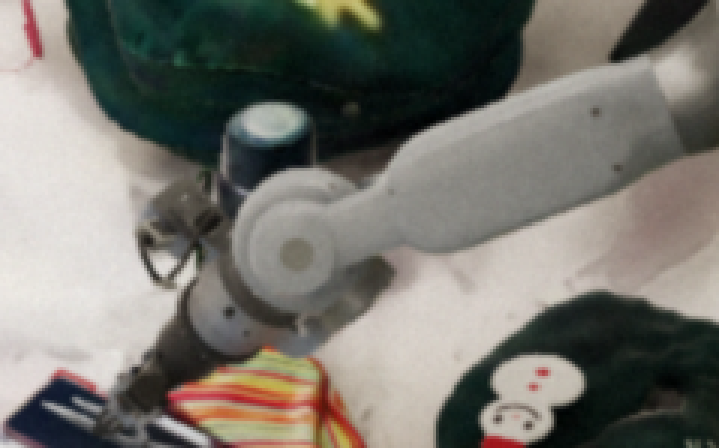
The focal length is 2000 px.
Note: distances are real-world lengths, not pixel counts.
Please compute the straight-line distance between the point at (494, 1) and the point at (398, 224). A rough figure will do. Spell it out.

Sixty-three centimetres

How far does the point at (515, 133) lie from the point of view of this shot? A rough figure will do. Spell it out.

One hundred twenty-three centimetres

camera to the point at (681, 115) distance pls
A rough figure will do. Spell it out.

One hundred twenty-two centimetres

Relative to the camera, is the point at (398, 224) farther off than the point at (40, 422)?

No

What's the distance between the point at (437, 190) and the point at (515, 133)? A rough figure will do. Spell it out.

Six centimetres

dist the point at (40, 422) to the point at (248, 7)? A rough figure will do. Spell it out.

Forty-six centimetres

